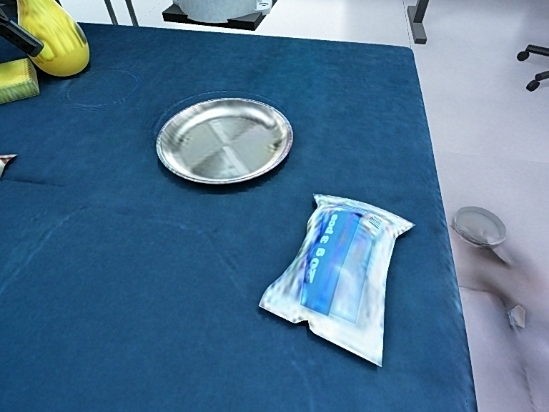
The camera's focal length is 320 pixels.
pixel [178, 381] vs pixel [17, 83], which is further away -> Pixel [17, 83]
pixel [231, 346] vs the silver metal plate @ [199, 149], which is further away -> The silver metal plate @ [199, 149]
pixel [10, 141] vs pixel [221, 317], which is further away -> Pixel [10, 141]
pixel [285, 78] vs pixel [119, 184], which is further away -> Pixel [285, 78]
